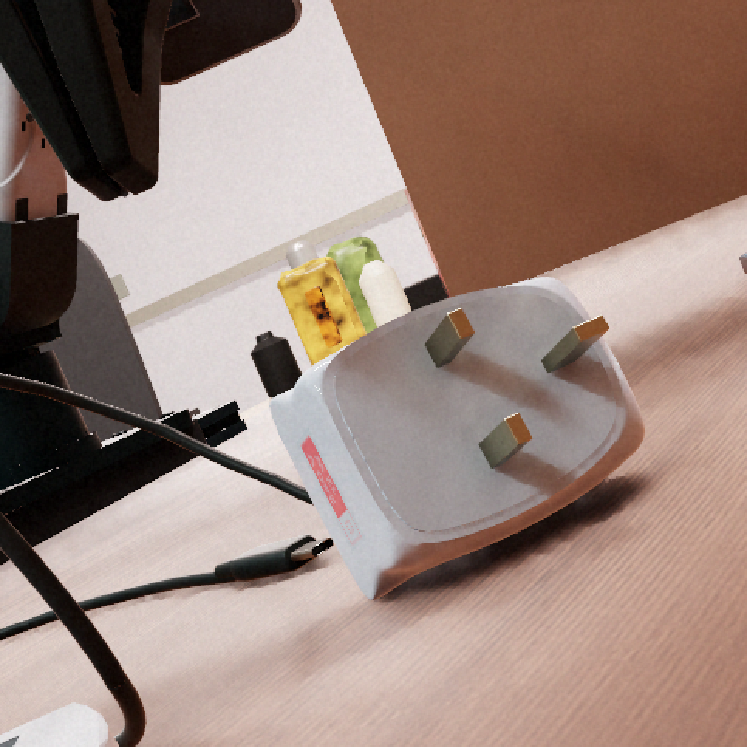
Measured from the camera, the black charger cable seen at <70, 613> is 212 millimetres away.
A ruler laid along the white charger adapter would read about 68 millimetres.
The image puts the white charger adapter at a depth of 278 millimetres.
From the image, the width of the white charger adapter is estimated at 48 millimetres.
